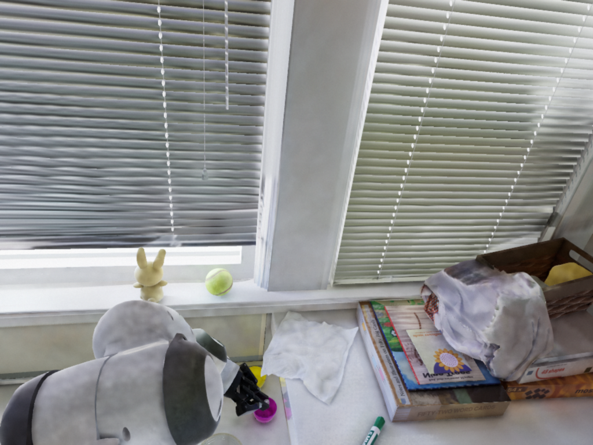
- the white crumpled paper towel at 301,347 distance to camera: 98.8 centimetres
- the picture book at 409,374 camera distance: 90.0 centimetres
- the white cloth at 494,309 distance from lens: 85.4 centimetres
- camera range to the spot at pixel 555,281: 101.2 centimetres
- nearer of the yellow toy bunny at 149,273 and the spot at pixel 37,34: the spot at pixel 37,34
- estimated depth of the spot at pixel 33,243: 87.9 centimetres
